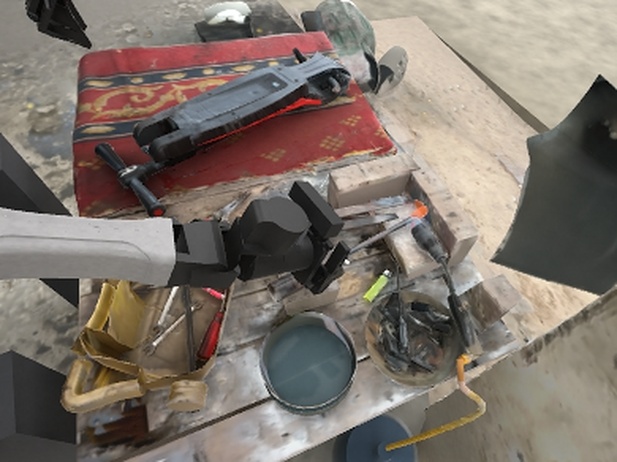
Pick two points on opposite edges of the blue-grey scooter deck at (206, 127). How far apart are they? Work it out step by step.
Real span ≈ 64.1 cm
Opposite edges: (122, 184), (319, 52)
Span in pixels = √((319 − 122)² + (184 − 52)²) = 237 px
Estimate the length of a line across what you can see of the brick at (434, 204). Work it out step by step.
Real span ≈ 21.5 cm
Opposite edges: (413, 171), (466, 254)
Span in pixels = √((466 − 413)² + (254 − 171)²) = 98 px
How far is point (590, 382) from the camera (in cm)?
54.9
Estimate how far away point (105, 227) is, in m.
0.366
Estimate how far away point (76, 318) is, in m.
1.390
